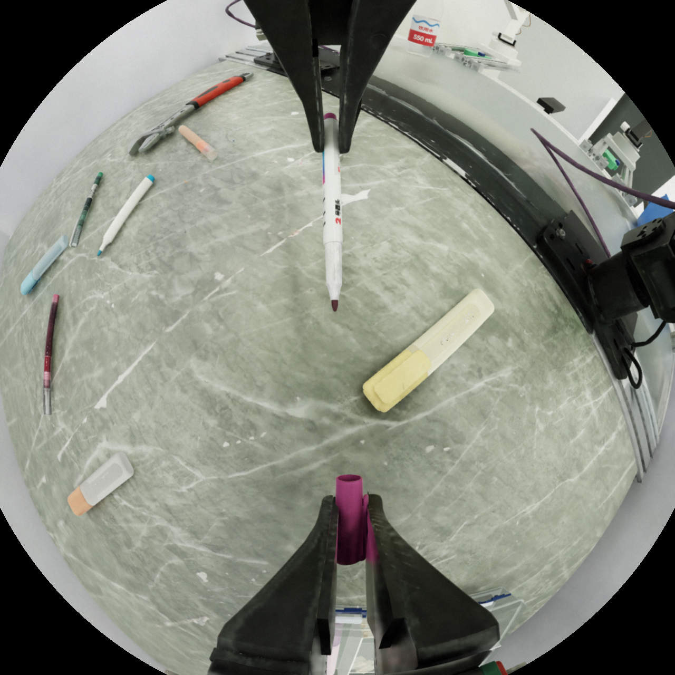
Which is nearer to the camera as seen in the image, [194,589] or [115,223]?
[194,589]

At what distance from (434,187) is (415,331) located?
0.151m

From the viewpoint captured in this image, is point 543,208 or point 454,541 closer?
point 454,541

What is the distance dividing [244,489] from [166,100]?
645 millimetres

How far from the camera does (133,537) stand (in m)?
0.137

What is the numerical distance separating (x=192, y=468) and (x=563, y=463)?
323mm

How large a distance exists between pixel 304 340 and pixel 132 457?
0.600ft

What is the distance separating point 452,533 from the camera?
0.149 m

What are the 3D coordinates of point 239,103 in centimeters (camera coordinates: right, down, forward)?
(-14.4, -34.5, 25.4)

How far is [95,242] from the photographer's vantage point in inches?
7.89

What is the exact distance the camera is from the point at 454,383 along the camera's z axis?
175 mm

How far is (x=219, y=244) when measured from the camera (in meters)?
0.196

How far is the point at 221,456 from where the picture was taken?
161 mm

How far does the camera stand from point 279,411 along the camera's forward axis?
16.9cm

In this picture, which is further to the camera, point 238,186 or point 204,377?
point 238,186

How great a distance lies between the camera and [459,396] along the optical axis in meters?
0.173

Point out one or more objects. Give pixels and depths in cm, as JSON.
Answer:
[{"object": "yellow highlighter pen", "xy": [471, 305], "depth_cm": 17.3}, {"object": "yellow highlighter cap", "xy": [386, 383], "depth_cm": 15.6}]

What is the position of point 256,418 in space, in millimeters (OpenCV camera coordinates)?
(-56, 56, 168)
